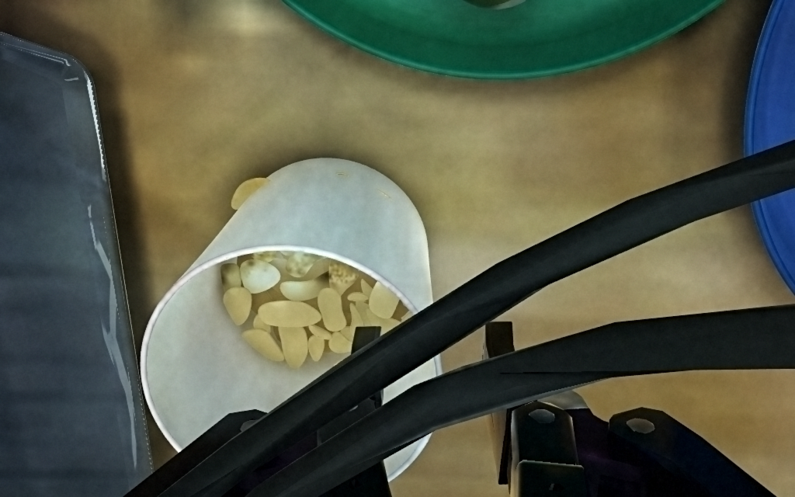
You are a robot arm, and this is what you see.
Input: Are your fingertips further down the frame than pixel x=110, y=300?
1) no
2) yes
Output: 2)
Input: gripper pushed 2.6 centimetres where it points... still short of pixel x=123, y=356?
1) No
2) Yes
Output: 2)
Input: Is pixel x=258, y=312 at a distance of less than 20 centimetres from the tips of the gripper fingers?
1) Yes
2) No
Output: 1)
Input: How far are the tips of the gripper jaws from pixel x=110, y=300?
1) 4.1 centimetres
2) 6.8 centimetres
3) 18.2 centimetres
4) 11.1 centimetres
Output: 4)
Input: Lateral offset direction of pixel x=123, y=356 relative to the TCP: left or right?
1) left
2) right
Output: 1)
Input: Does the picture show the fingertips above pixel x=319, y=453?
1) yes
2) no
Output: 1)
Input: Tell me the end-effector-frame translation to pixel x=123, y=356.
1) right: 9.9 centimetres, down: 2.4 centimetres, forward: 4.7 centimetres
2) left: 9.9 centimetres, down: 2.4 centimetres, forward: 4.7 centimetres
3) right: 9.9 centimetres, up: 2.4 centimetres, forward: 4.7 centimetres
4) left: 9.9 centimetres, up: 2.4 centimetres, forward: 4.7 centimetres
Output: 2)
